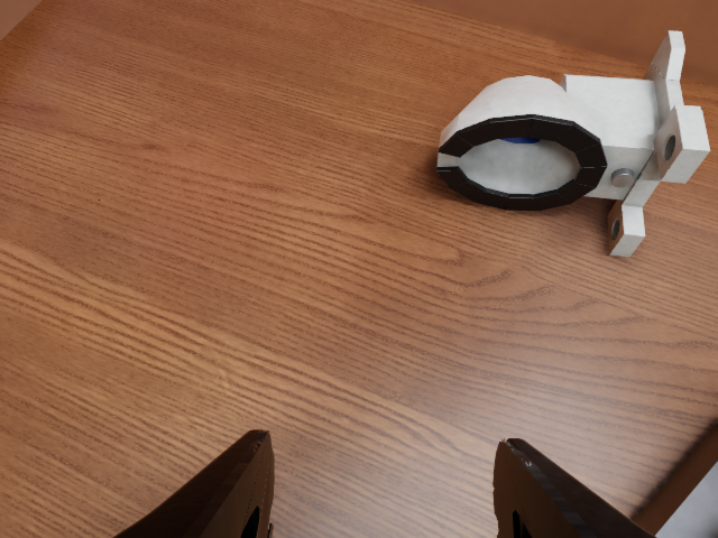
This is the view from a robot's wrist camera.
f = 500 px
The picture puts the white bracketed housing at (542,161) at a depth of 37.4 centimeters.
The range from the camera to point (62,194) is 38.8 centimeters.
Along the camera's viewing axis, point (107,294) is 35.2 centimeters out.
